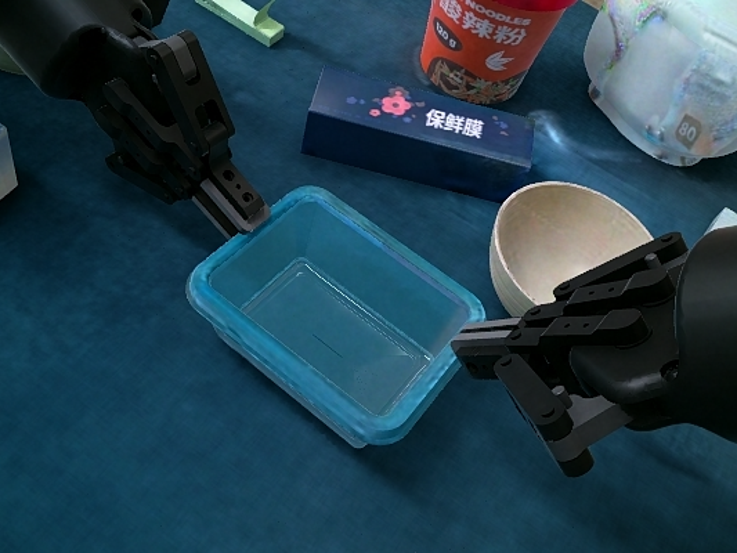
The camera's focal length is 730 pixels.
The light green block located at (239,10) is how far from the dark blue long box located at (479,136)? ~23.0cm
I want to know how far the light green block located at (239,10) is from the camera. Maybe 59.4cm.
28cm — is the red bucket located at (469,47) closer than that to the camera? No
